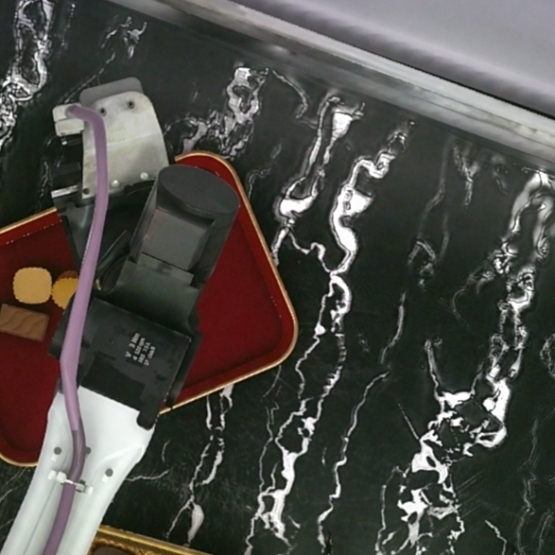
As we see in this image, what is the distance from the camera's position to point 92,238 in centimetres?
142.0

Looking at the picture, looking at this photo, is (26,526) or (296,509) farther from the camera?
(296,509)

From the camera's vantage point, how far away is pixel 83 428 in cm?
142.6

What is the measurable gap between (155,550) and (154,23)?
1.279 feet

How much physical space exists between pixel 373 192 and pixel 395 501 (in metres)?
0.23

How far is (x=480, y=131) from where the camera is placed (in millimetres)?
1782

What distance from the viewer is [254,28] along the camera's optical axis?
1787 millimetres

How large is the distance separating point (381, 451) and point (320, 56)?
0.30 m

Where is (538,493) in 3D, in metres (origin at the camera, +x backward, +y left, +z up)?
(-1.752, -0.192, -0.159)

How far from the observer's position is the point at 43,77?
5.749ft

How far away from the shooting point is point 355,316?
5.752 ft

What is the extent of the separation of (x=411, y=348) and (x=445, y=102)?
19.0 cm

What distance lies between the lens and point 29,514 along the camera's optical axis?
1427 millimetres

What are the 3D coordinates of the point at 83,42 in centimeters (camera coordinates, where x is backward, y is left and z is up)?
(-175.6, 14.3, 17.4)

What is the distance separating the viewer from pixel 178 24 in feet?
5.83

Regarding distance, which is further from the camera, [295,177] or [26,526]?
[295,177]
